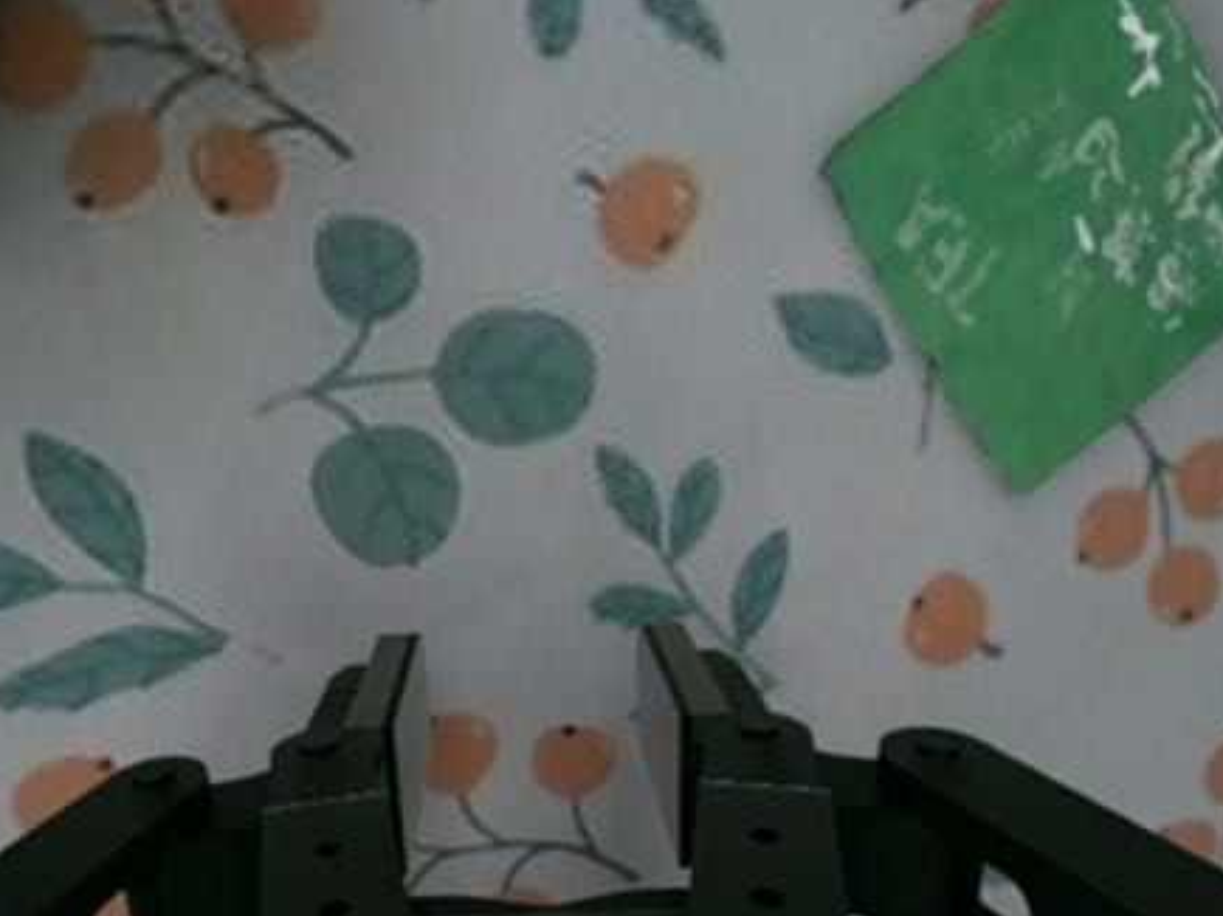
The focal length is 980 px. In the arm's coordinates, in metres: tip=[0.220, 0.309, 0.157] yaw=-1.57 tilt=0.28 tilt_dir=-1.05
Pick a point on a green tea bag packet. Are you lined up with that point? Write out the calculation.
Green tea bag packet: pixel (1049, 240)
Spot straight below the gripper: (458, 620)
Offset right in the image ~ 0.141 m
Offset up in the image ~ 0.077 m
Image right, in the arm's axes = (cos(yaw), sin(yaw)) = (cos(-1.57), sin(-1.57)) = (0.001, -1.000)
Image up, in the arm's axes = (-sin(yaw), cos(yaw)) = (1.000, 0.001)
Move = offset right * image right + offset up * image up = 0.141 * (0.001, -1.000) + 0.077 * (1.000, 0.001) = (0.077, -0.141) m
Target = tip + move = (0.220, 0.309) + (0.077, -0.141) = (0.297, 0.168) m
Length of the move = sqrt(0.077**2 + (-0.141)**2) = 0.161 m
Lined up (within 0.02 m)? 0.161 >= 0.02, so no
